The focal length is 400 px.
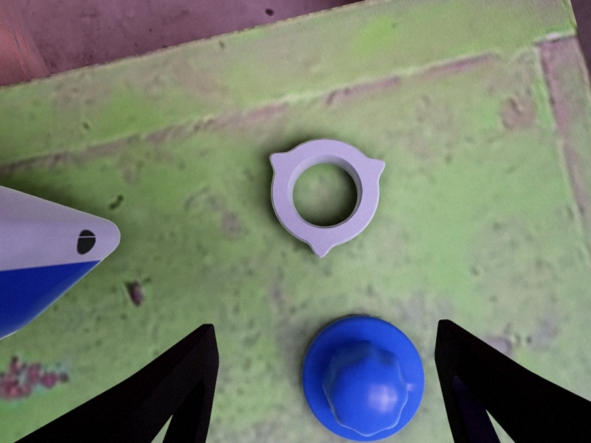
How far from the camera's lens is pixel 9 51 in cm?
80.1

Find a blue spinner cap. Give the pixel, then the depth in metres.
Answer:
(372, 382), 0.159 metres

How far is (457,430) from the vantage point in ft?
0.317

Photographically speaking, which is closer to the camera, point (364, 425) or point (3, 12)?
point (364, 425)

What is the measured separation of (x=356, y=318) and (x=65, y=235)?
0.405 ft

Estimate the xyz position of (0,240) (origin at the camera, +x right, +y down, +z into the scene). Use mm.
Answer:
(-87, 5, 121)

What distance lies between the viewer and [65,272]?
0.495 ft

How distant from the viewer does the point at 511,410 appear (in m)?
0.070

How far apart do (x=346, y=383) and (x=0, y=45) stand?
94.2cm

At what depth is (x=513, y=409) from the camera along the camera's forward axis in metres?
0.069

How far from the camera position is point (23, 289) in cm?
13.6

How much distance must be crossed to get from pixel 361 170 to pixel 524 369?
0.112 meters

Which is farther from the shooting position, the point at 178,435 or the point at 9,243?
the point at 9,243

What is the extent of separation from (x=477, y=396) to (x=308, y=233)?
102mm

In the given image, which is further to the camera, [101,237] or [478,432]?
[101,237]

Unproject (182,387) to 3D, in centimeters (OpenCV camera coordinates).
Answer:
(-2.4, 3.6, 8.9)

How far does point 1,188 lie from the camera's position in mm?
146

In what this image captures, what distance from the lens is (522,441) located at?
67 mm

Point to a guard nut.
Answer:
[319,154]
